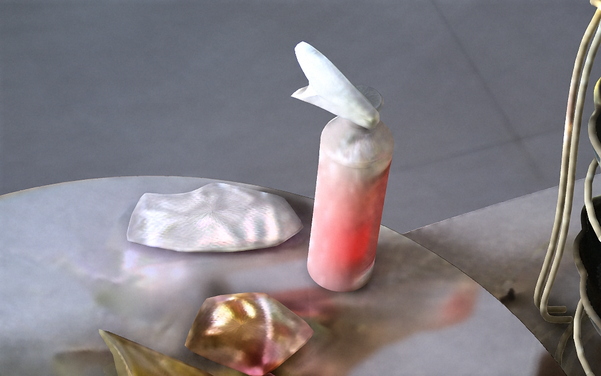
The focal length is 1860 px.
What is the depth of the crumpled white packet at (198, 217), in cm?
147.9
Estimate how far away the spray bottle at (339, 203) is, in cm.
140.2
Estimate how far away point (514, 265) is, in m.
1.52
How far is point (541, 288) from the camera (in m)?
1.45
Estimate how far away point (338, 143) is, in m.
1.34
